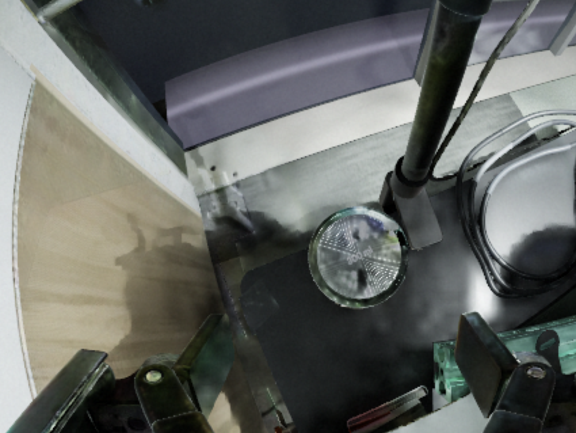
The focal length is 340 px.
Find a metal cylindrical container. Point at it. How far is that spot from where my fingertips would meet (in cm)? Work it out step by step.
Where the fingertips would meet: at (342, 321), depth ≈ 12.7 cm
Metal cylindrical container: at (358, 254), depth ≈ 19.4 cm
Ahead = object depth - fingertip depth = 19.4 - 12.7 = 6.7 cm
Right of the fingertips ≈ 1.0 cm
Down from the fingertips ≈ -1.4 cm
Straight-line distance = √(ahead² + right² + down²) = √(6.7² + 1.0² + (-1.4)²) = 6.9 cm
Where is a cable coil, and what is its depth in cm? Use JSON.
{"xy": [484, 253], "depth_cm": 24.7}
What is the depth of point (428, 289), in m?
0.250
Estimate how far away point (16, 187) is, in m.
0.332
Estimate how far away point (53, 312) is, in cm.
33.7
